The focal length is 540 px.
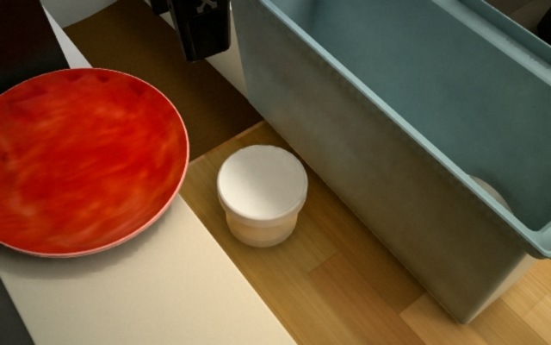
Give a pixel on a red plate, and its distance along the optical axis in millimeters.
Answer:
(67, 150), 236 millimeters

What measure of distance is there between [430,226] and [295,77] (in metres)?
0.121

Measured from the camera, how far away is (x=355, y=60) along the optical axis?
39.6 centimetres

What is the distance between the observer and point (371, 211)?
0.353 m

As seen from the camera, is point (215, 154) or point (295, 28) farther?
point (215, 154)

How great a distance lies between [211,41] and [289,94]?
0.081m

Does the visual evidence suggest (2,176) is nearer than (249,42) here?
Yes

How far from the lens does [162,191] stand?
0.219m

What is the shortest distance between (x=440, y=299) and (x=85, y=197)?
22.7 centimetres

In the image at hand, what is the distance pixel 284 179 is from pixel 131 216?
141mm

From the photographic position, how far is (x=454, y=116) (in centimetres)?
34.2

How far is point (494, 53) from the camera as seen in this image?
0.298 meters

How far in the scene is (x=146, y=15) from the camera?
0.677 meters

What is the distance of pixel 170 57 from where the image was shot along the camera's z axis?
0.638 metres

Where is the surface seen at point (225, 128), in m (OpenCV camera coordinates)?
(-0.054, -0.048, 0.580)

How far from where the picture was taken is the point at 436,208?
11.02 inches

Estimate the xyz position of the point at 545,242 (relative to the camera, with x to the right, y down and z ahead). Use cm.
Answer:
(11.2, 2.9, 22.5)
